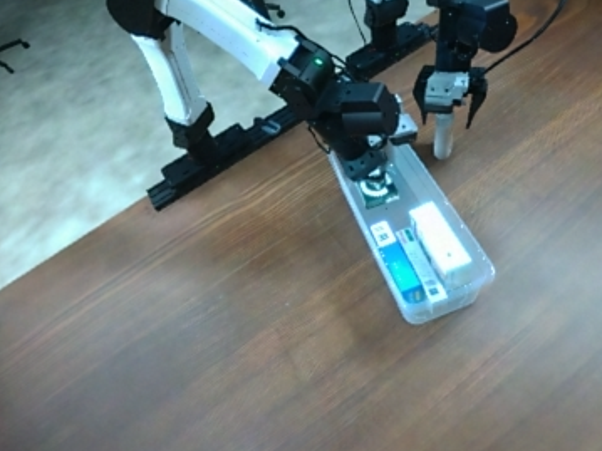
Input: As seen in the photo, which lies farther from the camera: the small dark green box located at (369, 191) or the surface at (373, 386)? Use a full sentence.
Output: When the small dark green box located at (369, 191) and the surface at (373, 386) are compared by camera distance, the farther is the small dark green box located at (369, 191).
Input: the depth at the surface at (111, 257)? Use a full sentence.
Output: The surface at (111, 257) sits 81.0 cm from the camera.
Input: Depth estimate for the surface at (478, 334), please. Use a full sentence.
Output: The estimated depth of the surface at (478, 334) from the camera is 59.3 cm.
